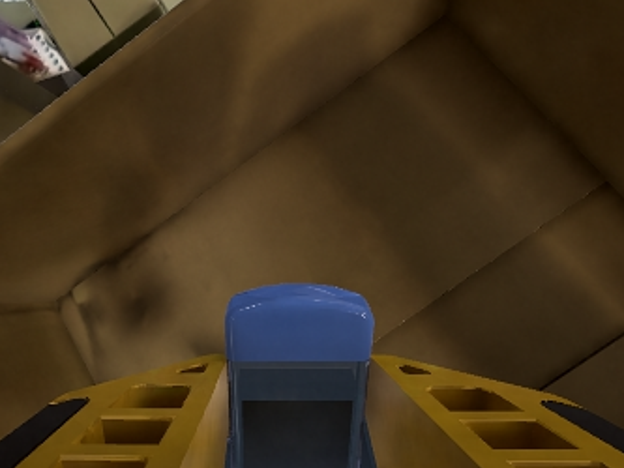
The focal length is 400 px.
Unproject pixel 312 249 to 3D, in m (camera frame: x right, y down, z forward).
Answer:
(-0.004, 0.009, 0.261)

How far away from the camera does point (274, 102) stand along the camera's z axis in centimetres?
22.9

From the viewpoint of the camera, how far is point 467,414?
6.6 centimetres

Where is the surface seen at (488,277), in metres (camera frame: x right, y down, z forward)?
(0.101, 0.025, 0.258)

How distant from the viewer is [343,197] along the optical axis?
264 millimetres

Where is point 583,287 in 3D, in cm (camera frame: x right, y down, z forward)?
(15.1, 2.9, 25.5)

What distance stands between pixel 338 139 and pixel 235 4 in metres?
0.129

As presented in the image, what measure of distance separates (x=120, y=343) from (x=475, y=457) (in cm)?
26.0

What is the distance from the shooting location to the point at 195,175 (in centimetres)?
24.2

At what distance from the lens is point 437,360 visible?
254 millimetres

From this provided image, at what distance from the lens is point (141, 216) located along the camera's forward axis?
9.51 inches

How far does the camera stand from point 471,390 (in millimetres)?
77

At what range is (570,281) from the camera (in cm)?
25.6

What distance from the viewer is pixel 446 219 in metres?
0.259

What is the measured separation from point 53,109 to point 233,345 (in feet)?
0.387
